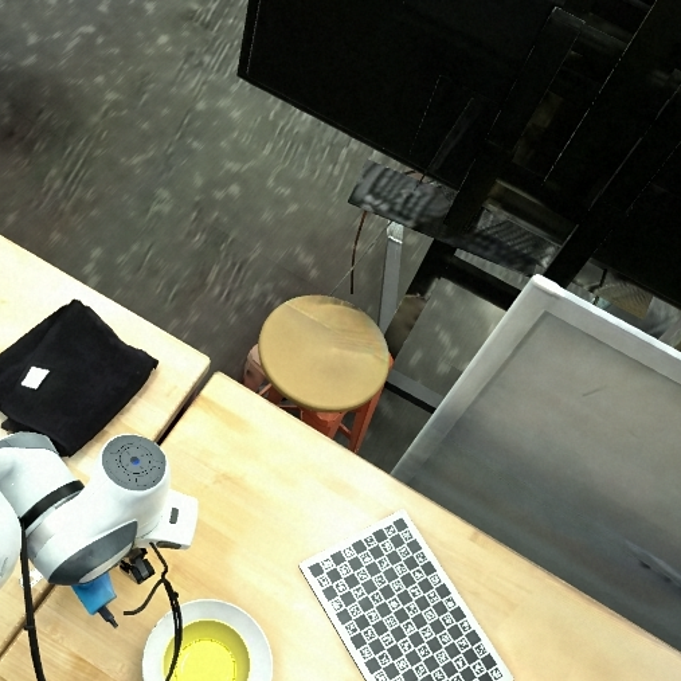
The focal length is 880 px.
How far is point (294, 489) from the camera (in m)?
1.408
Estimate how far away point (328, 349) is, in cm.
183.4
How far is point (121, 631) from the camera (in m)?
1.260
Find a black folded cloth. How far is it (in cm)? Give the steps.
Pixel: (69, 380)
Endpoints: (5, 430), (116, 333)
Size in pixels = sqrt((116 - 5)**2 + (430 - 333)**2) = 147 px
True size ~ 23.3 cm
Depth = focal length * true size / size in pixels = 880 * 23.3 / 147 = 139.5 cm
